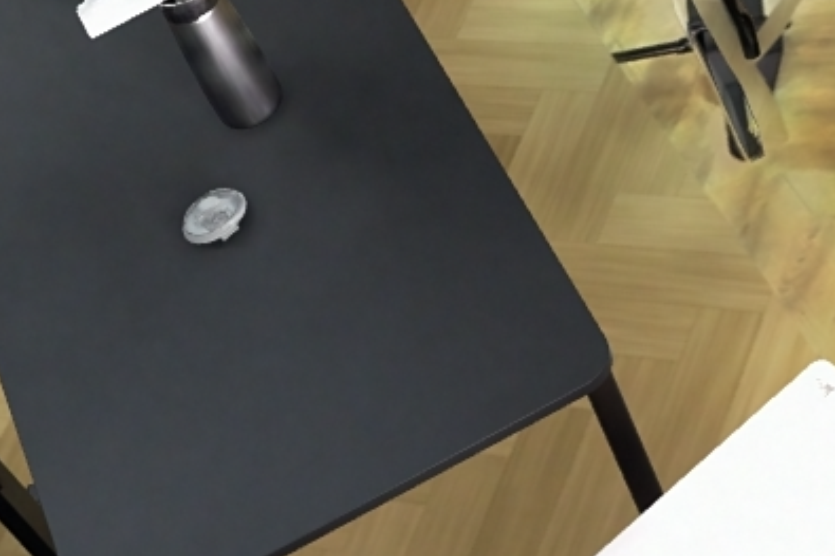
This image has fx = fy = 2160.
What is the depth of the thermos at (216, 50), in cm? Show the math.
True size ~ 8.7 cm
Endpoints: (190, 66), (249, 31)
Apparent size = sqrt((249 - 190)**2 + (66 - 31)**2) = 69 px
Distance = focal length * true size / apparent size = 2160 * 8.7 / 69 = 272.3 cm
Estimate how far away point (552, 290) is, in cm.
250.1
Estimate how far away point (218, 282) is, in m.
2.713
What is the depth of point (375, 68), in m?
2.811
